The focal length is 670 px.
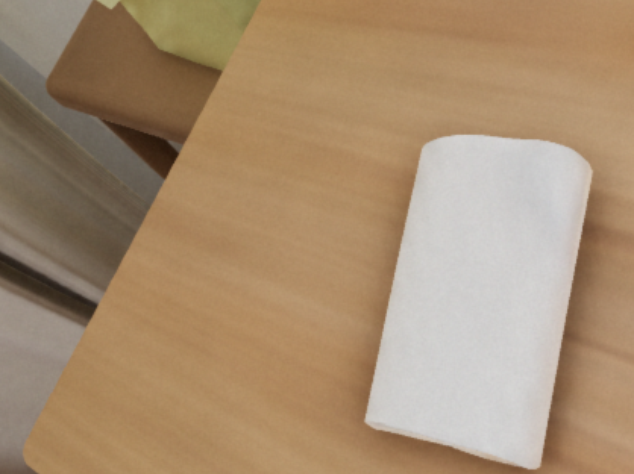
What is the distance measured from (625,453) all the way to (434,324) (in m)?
0.055

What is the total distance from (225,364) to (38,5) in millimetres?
703

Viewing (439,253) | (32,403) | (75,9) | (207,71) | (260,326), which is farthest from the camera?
(32,403)

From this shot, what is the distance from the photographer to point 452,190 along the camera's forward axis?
174mm

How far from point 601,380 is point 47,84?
0.490 metres

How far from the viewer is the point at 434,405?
15.9 cm

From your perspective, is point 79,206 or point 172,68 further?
point 79,206

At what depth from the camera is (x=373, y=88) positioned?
23.4cm

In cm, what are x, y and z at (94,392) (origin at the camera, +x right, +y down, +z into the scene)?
(-7.8, 5.5, 22.5)

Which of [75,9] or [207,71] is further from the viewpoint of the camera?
[75,9]

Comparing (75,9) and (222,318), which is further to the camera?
(75,9)

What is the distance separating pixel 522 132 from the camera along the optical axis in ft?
0.689

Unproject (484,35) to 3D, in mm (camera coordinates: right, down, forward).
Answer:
(52, -64, 228)

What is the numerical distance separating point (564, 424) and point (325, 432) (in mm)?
62

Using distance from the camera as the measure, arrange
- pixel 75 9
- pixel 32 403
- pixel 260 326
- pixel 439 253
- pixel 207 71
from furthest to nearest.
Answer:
pixel 32 403 > pixel 75 9 > pixel 207 71 > pixel 260 326 > pixel 439 253

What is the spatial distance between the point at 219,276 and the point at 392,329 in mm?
77

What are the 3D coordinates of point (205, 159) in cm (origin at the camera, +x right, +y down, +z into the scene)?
(-4.2, -2.9, 24.8)

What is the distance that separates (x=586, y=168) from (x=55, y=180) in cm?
74.6

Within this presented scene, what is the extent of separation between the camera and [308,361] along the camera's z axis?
204 mm

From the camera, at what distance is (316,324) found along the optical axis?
20.8 cm

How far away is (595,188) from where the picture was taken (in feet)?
0.644

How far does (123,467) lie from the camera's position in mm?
211

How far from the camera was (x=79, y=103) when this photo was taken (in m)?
0.523
